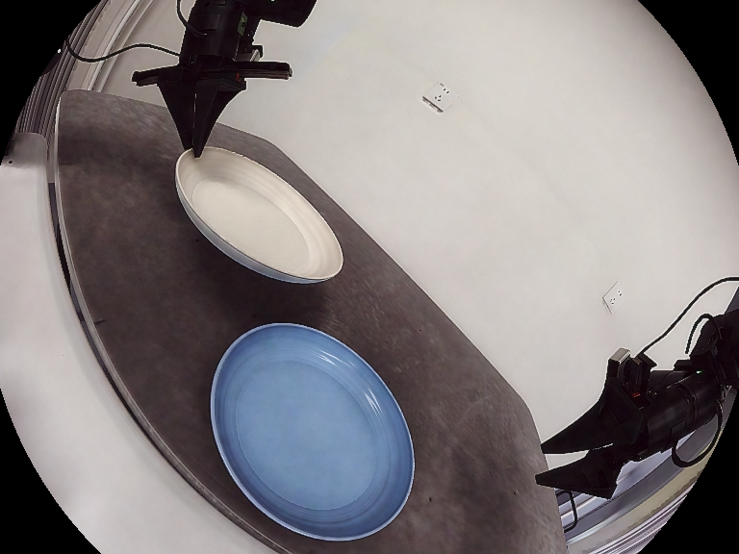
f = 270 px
Q1. Please estimate how far the blue plate at [336, 454] lies from the white plate at [263, 214].
A1. The distance is about 0.252 m.

Q2. Checking: how far is the blue plate at [336, 454] from my camera right now?
A2. Looks like 0.194 m.

Q3. Give me the range from the camera to the spot at [212, 475].
A3. The depth is 0.115 m.

Q4. How much farther away does the spot at [398, 347] sit than the white plate at [263, 214]?
A4. Looks like 0.160 m.

Q5. is the spot at [253, 311] further away than 0.5 m from cam
Return a boolean.
A5. false

